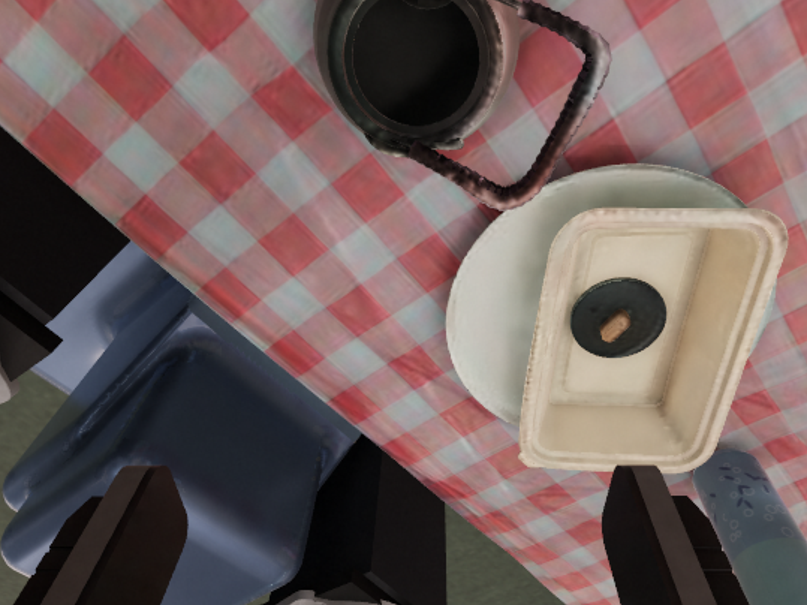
> What depth would a depth sensor at the camera report for the dark grey teapot @ <396, 56> (centimetres)? Reply in plain English.
The image puts the dark grey teapot @ <396, 56> at a depth of 28.9cm.
> Which is in closer range of the fingertips, the point at <494, 59> or the beige rectangular food box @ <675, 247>? Reply in plain English.
The jaws are nearer to one of the point at <494, 59> and the beige rectangular food box, namely the point at <494, 59>.
> How far must the arm move sideways so the gripper is aligned with the point at <20, 208> (centimetres)? Reply in plain English.
The horizontal offset in the image from the tool tip to the point at <20, 208> is 29.0cm left.
